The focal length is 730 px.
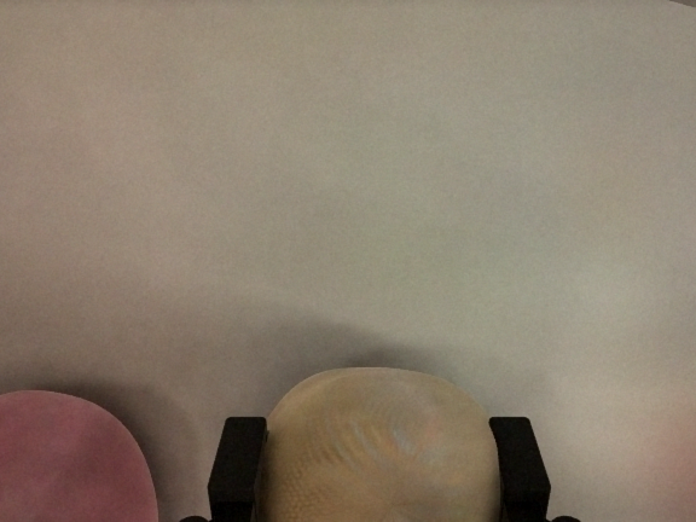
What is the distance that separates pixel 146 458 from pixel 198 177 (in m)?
0.076

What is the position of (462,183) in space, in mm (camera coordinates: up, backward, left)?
(22, -201, -32)

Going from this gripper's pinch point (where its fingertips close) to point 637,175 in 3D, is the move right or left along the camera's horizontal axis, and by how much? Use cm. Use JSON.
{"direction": "right", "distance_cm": 7.5}

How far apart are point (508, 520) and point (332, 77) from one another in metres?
0.139

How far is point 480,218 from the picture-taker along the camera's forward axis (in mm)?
198

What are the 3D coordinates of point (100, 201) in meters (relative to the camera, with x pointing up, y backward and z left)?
(0.017, -0.202, 0.068)

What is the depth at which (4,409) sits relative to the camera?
16.1 centimetres

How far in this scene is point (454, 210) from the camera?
0.652 feet

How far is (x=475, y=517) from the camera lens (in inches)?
4.59

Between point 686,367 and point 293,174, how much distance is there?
116 millimetres

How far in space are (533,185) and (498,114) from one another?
0.078 ft

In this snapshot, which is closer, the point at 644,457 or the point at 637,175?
the point at 644,457

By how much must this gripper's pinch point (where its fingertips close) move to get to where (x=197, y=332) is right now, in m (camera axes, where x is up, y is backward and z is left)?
(0.020, -0.054, 0.045)

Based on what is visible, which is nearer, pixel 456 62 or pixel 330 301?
pixel 330 301

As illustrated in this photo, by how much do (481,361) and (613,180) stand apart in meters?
0.064

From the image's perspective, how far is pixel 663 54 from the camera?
0.212 m

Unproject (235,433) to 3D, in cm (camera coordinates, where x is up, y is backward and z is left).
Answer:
(-3.1, -13.1, 2.0)

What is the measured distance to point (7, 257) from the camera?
198mm

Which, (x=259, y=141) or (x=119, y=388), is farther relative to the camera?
(x=259, y=141)

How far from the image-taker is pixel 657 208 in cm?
19.8

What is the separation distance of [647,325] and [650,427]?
26mm

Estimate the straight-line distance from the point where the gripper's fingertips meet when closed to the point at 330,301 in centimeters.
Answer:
6.3

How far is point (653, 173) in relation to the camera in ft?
0.659

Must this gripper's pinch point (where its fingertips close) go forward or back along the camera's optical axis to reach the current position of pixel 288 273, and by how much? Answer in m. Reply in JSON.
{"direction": "forward", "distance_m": 0.058}

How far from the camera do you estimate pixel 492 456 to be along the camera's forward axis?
0.403 feet
